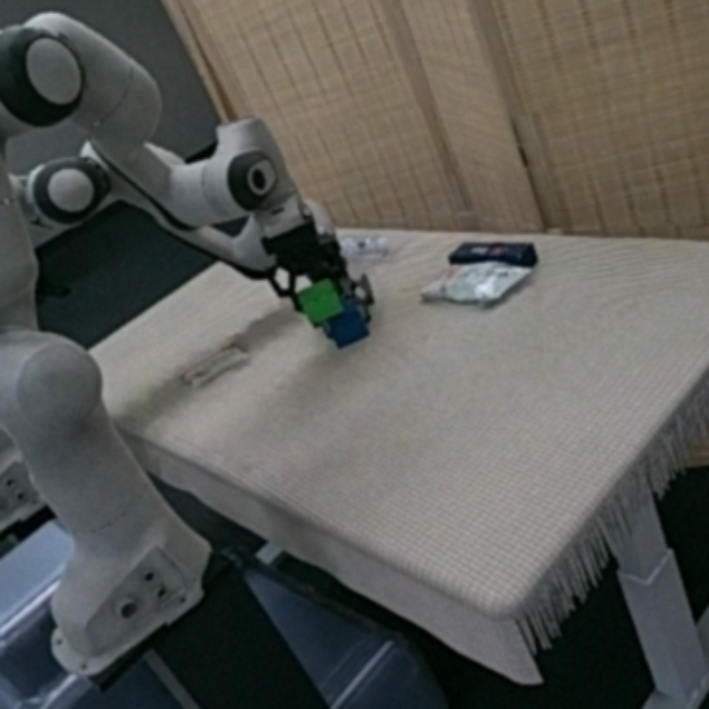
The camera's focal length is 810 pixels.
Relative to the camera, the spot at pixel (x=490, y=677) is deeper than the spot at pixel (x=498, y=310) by 0.28 m.
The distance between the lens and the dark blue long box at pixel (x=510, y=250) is 1.43 m.
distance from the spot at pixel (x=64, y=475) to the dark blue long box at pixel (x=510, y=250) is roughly 0.84 m
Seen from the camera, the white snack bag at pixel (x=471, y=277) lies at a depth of 1.42 m.
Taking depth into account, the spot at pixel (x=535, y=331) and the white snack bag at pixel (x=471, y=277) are 0.21 m apart.
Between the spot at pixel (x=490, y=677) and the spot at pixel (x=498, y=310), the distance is 0.78 m.
